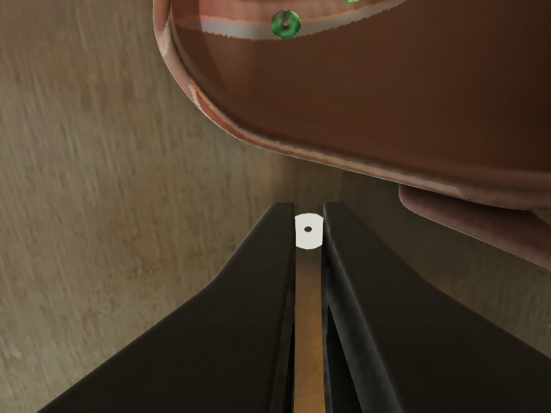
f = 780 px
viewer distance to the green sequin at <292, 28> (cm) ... 15.1
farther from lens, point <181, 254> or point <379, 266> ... point <181, 254>
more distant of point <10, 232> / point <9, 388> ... point <9, 388>
